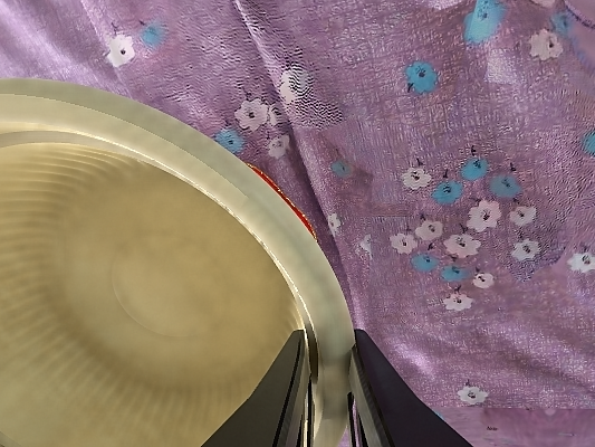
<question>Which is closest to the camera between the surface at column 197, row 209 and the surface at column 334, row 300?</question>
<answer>the surface at column 334, row 300</answer>
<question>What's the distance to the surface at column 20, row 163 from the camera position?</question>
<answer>9.4 centimetres</answer>
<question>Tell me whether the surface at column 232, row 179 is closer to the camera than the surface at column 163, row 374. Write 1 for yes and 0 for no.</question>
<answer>1</answer>
